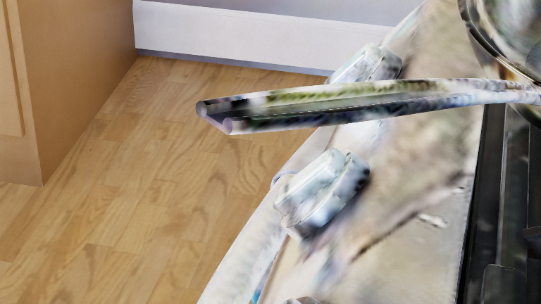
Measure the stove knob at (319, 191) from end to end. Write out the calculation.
Real size ≈ 5.6 cm
Edges: (281, 222), (361, 158)
Size in pixels = √((361 − 281)² + (222 − 158)²) = 102 px
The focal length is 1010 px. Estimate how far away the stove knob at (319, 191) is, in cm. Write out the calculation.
Depth = focal length × real size / size in pixels = 1010 × 5.6 / 102 = 55.5 cm
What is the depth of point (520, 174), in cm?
51.9
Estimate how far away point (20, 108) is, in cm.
203.4
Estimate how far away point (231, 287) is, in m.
0.585
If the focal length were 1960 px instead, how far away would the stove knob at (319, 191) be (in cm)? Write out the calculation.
Depth = focal length × real size / size in pixels = 1960 × 5.6 / 102 = 107.6 cm
